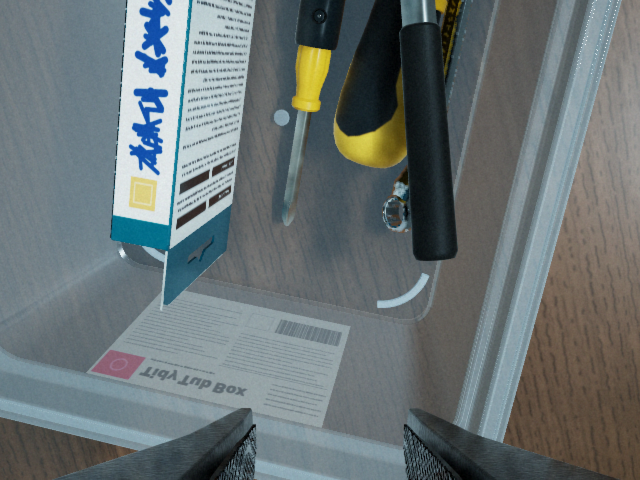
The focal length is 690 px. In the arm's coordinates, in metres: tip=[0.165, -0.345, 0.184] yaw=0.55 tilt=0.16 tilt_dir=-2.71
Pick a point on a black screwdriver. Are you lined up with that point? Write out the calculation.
Black screwdriver: pixel (310, 81)
Where the gripper would land: (380, 253)
Error right in the picture ≈ -0.028 m
Error up in the picture ≈ 0.073 m
Picture right, in the arm's axes = (cos(yaw), sin(yaw)) = (cos(0.55), sin(0.55)) = (0.853, 0.523)
Picture up, in the arm's axes = (-sin(yaw), cos(yaw)) = (-0.523, 0.853)
Move = error right * picture right + error up * picture up = -0.028 * (0.853, 0.523) + 0.073 * (-0.523, 0.853) = (-0.062, 0.048) m
New position = tip + move = (0.165, -0.345) + (-0.062, 0.048) = (0.103, -0.297) m
Length of the move = sqrt((-0.062)^2 + 0.048^2) = 0.078 m
Lined up (within 0.02 m)? 0.078 >= 0.02, so no
